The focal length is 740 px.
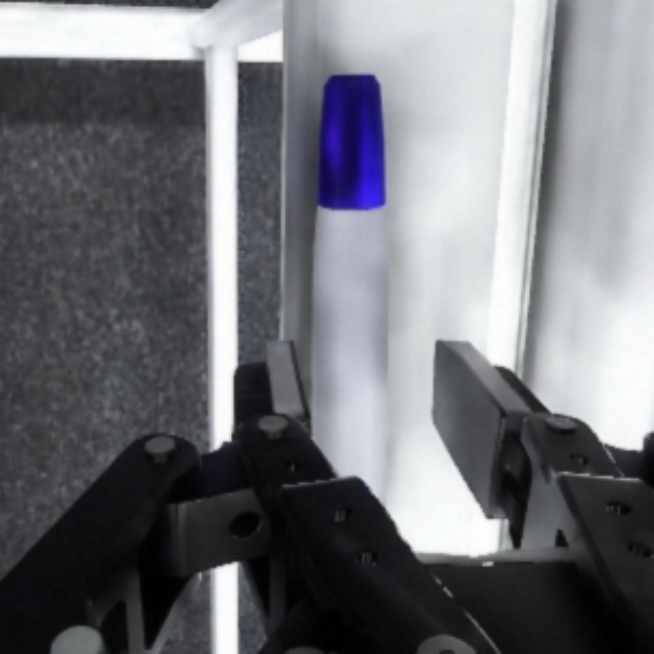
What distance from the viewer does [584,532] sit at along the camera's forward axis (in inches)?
3.78

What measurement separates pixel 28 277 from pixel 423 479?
80.5 centimetres

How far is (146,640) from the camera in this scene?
0.356 ft

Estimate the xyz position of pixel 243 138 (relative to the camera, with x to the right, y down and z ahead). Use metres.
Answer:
(-0.107, -0.241, 0.922)

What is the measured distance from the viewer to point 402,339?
190 millimetres

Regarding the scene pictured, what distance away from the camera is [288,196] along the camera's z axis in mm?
163

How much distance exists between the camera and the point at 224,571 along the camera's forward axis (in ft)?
2.959

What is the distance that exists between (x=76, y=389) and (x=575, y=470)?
36.11 inches

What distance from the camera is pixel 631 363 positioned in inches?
7.03

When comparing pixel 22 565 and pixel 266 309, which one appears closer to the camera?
pixel 22 565

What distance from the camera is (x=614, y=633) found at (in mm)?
83

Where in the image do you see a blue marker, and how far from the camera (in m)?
(352, 361), 0.168 m

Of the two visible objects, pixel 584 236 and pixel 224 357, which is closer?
pixel 584 236

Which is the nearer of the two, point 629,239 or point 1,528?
point 629,239

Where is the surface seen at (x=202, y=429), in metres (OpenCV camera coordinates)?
(-0.174, 0.141, 1.023)

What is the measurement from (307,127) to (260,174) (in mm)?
797

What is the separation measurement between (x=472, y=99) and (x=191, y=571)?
123 mm

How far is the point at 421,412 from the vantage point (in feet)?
0.649
